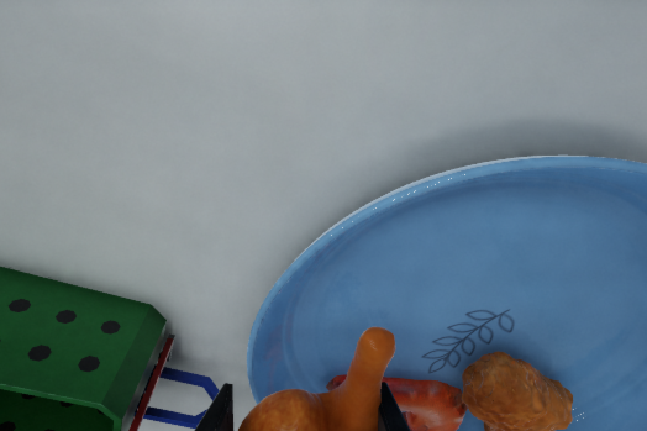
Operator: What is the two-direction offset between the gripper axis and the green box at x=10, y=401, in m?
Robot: 0.145 left, 0.029 down
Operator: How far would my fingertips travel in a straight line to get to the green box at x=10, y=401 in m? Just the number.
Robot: 0.156
